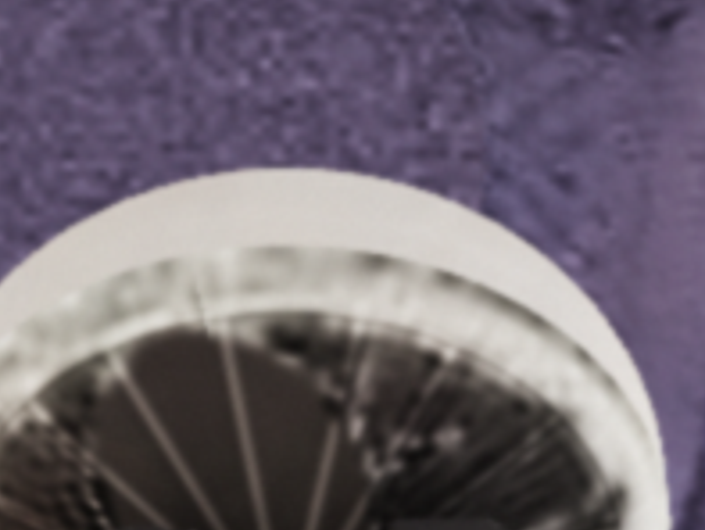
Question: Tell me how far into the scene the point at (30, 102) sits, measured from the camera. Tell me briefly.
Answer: Somewhere near 21.6 cm.

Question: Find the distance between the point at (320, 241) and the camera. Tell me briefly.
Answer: Looks like 14.4 cm.

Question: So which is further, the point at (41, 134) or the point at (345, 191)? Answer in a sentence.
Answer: The more distant is the point at (41, 134).

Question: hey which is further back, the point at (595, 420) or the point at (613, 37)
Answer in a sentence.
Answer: My answer is the point at (613, 37).

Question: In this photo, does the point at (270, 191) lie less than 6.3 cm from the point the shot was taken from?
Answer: no

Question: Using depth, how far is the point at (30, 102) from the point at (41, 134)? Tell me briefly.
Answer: About 0.3 cm apart.

